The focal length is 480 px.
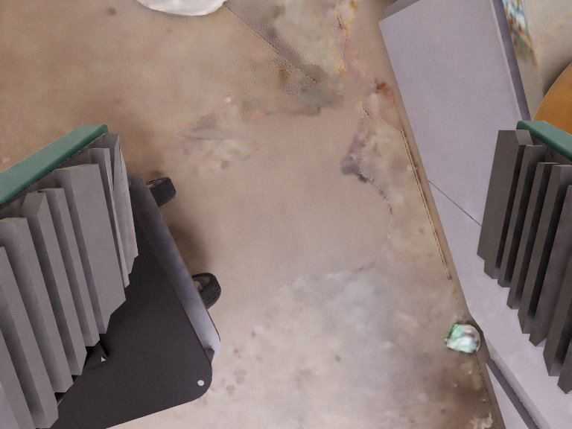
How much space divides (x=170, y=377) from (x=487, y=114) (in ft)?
2.394

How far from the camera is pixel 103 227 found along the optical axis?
0.068 metres

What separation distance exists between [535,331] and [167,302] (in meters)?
0.867

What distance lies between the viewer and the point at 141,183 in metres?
0.924

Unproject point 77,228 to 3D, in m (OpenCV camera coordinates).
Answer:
(-0.026, 0.002, 0.061)

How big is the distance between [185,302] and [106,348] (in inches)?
6.80

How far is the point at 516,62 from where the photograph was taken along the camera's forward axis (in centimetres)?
42.6

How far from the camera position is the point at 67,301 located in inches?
2.28

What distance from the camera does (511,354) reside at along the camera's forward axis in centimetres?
88.0

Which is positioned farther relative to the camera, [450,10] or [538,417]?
[538,417]

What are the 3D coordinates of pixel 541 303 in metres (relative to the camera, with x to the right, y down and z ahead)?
(0.033, 0.011, 0.062)

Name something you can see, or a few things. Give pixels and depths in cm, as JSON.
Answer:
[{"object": "pale grey panel", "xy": [516, 415], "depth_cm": 104.2}, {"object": "small wrapper", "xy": [465, 337], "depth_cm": 131.1}]

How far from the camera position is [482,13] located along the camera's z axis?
18.36 inches

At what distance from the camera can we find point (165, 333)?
900 millimetres

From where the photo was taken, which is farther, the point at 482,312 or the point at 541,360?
the point at 482,312

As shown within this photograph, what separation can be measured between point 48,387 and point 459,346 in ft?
4.625

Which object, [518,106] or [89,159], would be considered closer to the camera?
[89,159]

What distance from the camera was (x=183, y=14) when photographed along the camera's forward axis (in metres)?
1.078
